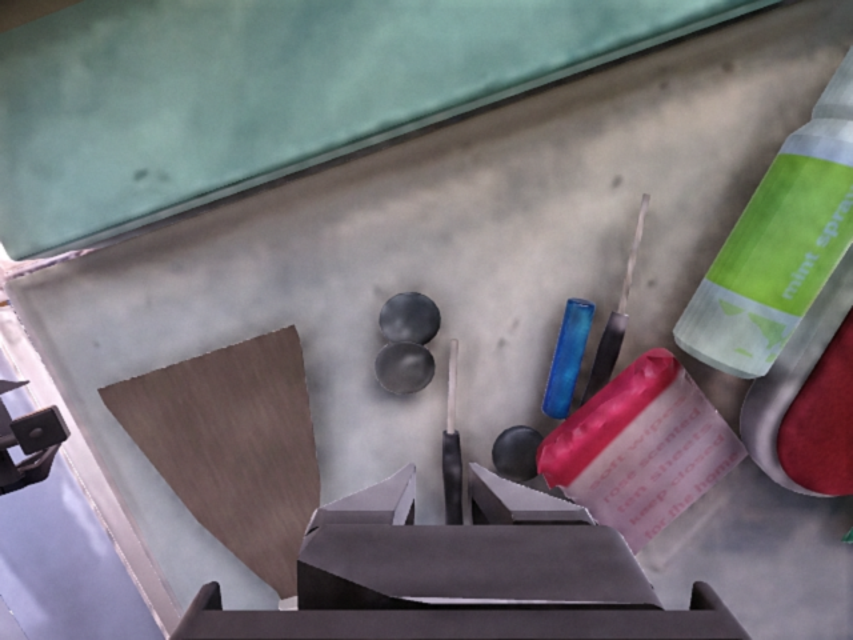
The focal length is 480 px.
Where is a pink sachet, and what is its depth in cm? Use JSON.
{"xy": [627, 478], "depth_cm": 17.7}
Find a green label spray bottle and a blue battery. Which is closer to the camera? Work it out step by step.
Green label spray bottle: pixel (789, 275), depth: about 14.0 cm
Blue battery: pixel (564, 380), depth: about 16.8 cm
Comparison: 14.0 < 16.8
Closer to the camera: green label spray bottle
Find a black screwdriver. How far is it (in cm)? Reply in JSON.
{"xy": [448, 454], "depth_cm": 18.0}
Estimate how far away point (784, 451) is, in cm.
16.3
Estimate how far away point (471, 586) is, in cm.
9.3
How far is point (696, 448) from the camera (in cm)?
18.0
